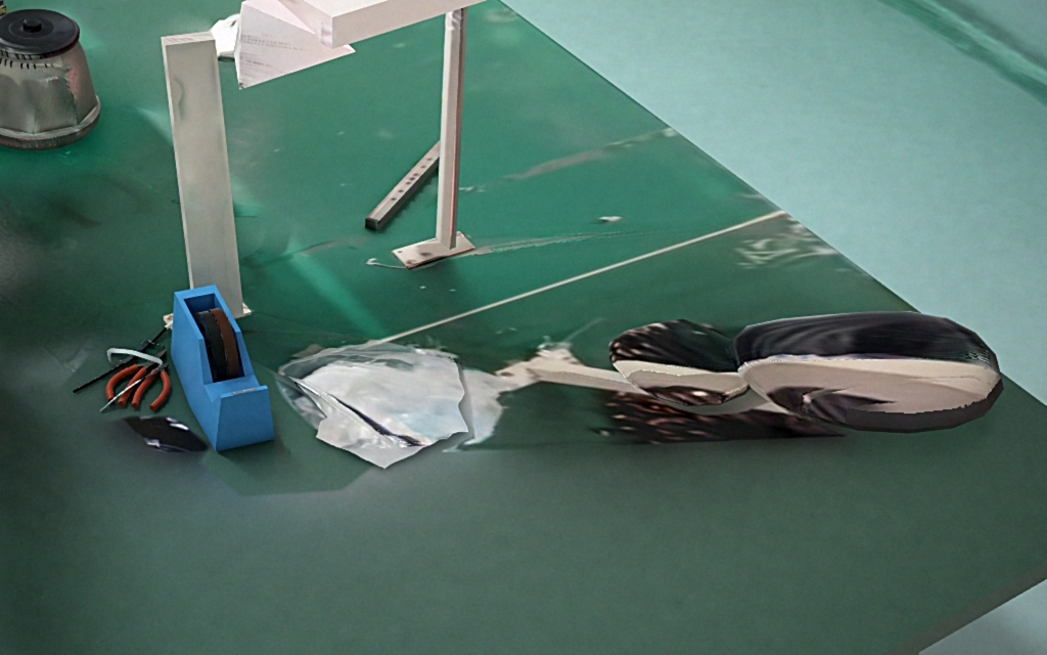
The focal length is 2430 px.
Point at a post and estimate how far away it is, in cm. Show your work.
Pixel: (214, 232)
Opposite edges: (178, 180), (228, 173)
Size in the image = √((228 − 178)² + (180 − 173)²) = 50 px
Physical size ≈ 5.9 cm
Depth = focal length × physical size ÷ size in the image = 2430 × 5.9 ÷ 50 = 286.7 cm
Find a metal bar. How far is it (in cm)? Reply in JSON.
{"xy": [388, 208], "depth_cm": 308.4}
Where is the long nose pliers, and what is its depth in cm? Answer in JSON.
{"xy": [125, 373], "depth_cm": 277.5}
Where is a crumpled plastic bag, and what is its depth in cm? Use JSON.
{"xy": [422, 409], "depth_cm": 273.8}
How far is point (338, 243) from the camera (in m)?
3.037
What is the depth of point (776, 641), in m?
2.474
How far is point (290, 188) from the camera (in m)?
3.136
